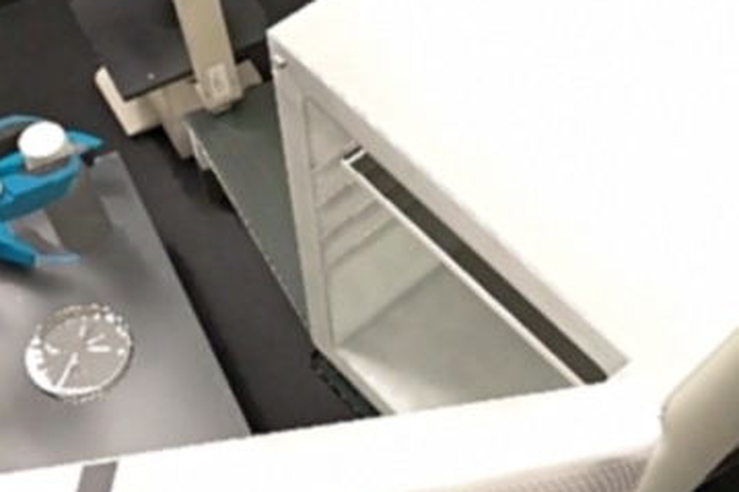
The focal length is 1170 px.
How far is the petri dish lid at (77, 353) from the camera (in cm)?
102.8
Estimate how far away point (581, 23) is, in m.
0.753
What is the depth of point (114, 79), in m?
1.262
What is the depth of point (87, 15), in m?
1.310
